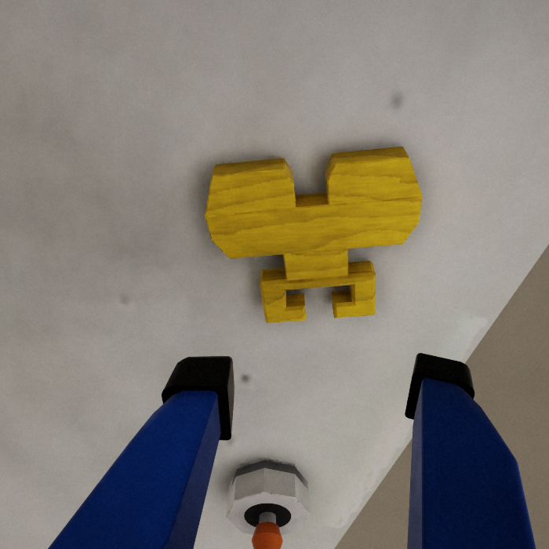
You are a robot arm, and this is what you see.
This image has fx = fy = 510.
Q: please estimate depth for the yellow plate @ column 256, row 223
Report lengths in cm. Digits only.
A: 12.1
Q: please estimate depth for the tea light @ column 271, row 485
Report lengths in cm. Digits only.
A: 17.7
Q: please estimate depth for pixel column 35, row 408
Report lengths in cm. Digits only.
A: 17.1
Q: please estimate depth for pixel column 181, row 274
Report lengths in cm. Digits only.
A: 13.9
